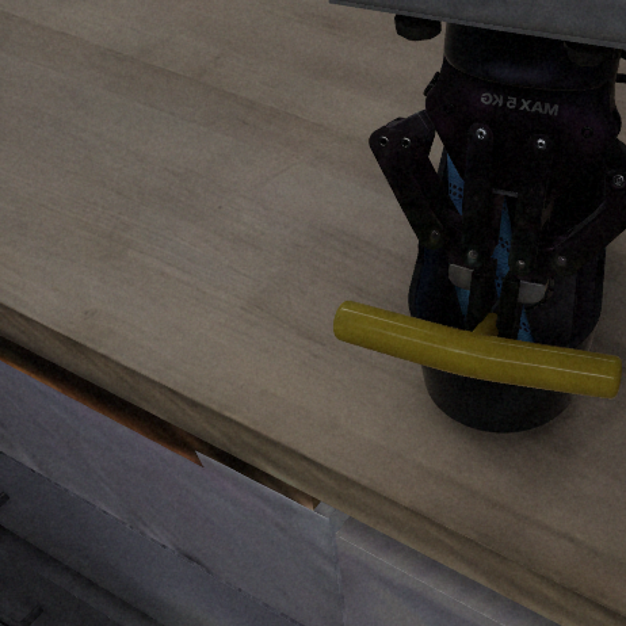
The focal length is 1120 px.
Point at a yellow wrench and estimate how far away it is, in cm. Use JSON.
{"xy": [591, 376], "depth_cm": 47.3}
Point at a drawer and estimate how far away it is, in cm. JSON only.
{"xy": [298, 583], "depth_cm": 67.1}
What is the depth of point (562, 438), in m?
0.566
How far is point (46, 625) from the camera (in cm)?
98.9
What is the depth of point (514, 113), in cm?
47.4
